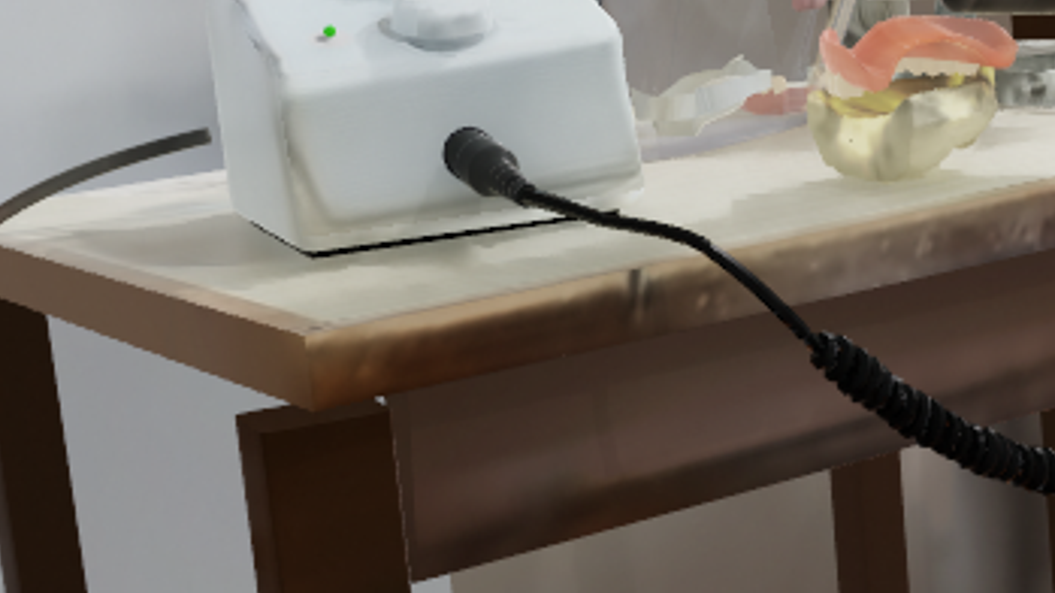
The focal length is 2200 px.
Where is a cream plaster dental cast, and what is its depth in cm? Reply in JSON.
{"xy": [932, 116], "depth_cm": 70.4}
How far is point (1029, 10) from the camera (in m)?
0.691
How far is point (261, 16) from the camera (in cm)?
69.8
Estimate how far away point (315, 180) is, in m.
0.671
